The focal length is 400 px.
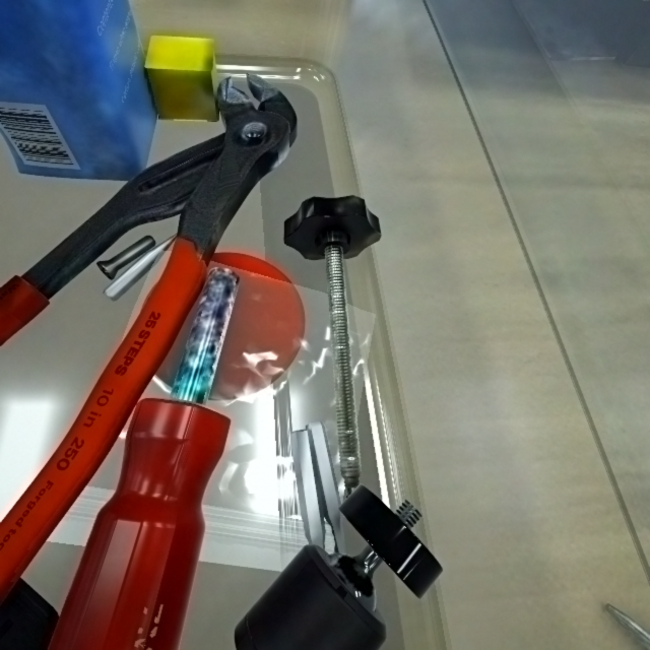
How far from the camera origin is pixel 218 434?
4.46 inches

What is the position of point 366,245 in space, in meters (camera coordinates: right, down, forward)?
(0.016, -0.032, 0.159)

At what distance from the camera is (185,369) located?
12.1cm

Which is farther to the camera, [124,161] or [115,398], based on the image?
[124,161]

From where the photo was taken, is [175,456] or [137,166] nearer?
[175,456]

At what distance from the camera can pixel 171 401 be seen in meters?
0.108

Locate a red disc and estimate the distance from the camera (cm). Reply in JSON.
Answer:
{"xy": [258, 263], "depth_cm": 15.6}

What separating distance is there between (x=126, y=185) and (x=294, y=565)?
0.498 feet

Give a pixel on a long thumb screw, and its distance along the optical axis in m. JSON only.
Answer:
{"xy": [345, 231], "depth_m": 0.147}

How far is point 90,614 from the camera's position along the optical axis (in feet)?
0.284

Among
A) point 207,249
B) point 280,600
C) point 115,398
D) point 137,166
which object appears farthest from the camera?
point 137,166

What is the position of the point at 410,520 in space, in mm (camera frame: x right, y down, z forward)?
(23, 52, 106)

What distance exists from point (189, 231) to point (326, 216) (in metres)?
0.052

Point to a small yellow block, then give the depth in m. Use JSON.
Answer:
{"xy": [175, 84], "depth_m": 0.178}

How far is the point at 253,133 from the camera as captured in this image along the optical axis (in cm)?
17.1

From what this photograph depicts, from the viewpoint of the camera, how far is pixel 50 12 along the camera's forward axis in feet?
0.382

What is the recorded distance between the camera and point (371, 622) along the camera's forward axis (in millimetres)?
90

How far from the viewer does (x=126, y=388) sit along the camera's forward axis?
119 mm

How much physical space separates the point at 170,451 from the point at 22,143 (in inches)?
5.49

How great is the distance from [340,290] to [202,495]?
0.078 metres
